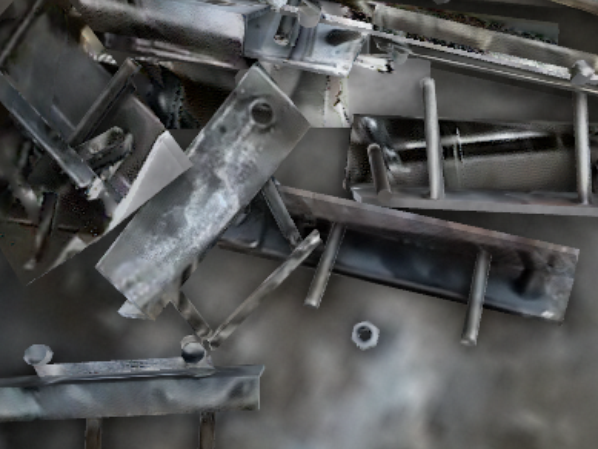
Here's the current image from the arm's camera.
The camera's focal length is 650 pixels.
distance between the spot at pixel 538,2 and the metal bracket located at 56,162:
26 cm
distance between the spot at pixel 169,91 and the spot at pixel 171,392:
17 cm
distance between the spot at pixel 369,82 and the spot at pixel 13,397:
25 cm
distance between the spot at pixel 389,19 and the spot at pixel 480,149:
9 cm
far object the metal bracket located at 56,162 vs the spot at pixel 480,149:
the spot at pixel 480,149
